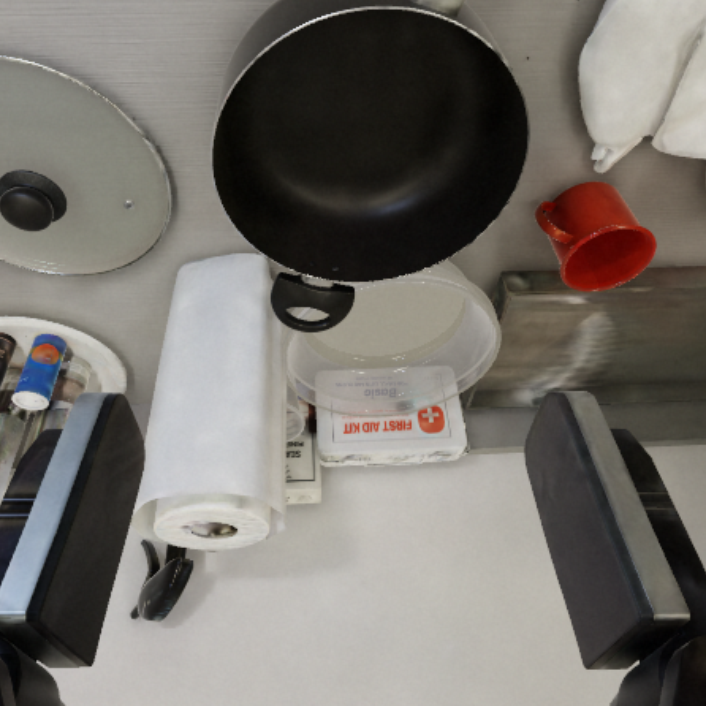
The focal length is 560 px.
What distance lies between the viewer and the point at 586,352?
820mm

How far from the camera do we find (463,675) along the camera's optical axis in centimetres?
67.8

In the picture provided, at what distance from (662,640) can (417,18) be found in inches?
18.31

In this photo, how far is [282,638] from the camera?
2.262 feet

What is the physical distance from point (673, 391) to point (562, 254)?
1.535 feet

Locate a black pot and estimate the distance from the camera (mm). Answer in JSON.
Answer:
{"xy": [398, 95], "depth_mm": 480}

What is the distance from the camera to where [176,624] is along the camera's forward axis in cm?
69.2

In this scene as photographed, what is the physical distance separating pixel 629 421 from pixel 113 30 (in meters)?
0.836

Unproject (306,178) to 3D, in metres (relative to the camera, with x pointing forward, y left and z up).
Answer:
(0.540, 0.047, 0.175)

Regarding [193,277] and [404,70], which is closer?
[404,70]

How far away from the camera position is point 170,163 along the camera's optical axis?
51.8 centimetres

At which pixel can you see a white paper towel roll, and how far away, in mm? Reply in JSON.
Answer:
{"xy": [231, 330], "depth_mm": 552}

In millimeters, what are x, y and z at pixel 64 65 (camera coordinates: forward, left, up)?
(435, 240, 239)

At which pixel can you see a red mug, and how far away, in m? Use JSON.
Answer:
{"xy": [594, 255], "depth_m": 0.617}

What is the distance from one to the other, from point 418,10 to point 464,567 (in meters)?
0.650

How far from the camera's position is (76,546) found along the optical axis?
0.078m

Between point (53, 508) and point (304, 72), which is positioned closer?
point (53, 508)

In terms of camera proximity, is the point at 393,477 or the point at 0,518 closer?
the point at 0,518

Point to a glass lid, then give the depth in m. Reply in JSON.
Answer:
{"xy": [13, 138], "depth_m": 0.454}

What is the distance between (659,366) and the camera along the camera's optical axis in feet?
2.840

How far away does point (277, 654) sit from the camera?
0.680 meters

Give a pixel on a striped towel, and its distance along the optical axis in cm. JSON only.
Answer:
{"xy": [705, 84], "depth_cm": 46.8}
